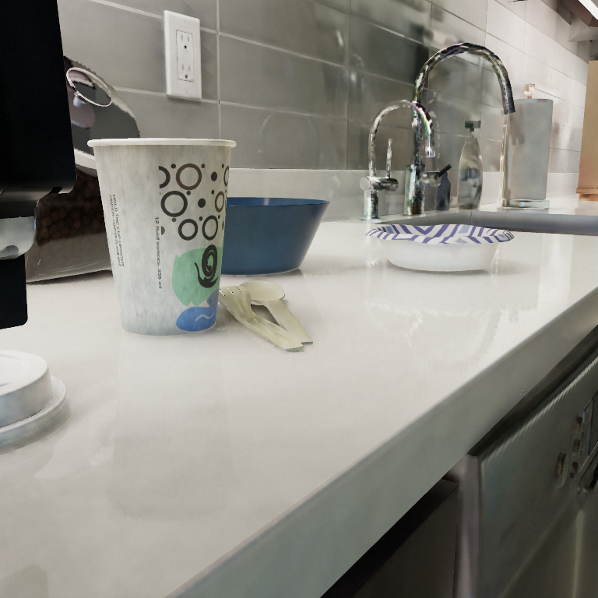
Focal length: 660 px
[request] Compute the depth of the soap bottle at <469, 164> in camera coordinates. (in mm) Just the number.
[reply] 1732
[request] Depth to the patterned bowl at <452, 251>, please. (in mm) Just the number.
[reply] 626
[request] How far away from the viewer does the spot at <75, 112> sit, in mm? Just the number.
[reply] 561
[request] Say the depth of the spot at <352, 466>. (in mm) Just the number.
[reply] 222
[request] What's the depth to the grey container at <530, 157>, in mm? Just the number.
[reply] 1842
